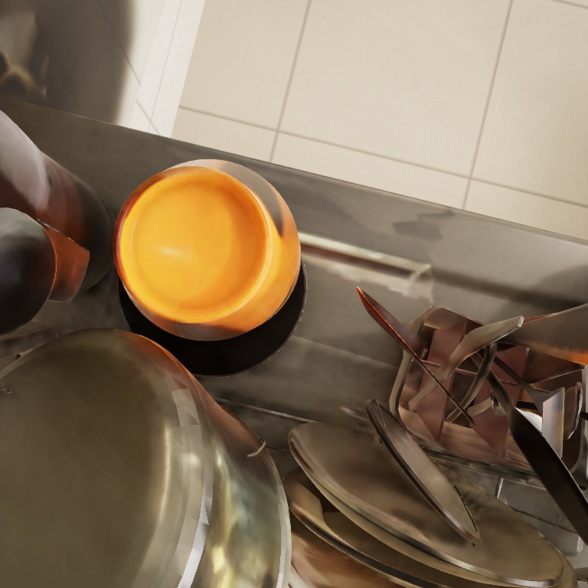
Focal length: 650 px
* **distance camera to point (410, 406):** 22.3 inches
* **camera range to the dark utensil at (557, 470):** 13.3 inches
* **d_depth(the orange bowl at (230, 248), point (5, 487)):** 2.3 inches
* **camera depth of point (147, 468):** 12.0 inches
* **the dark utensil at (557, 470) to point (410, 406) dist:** 9.1 inches
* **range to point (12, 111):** 22.8 inches
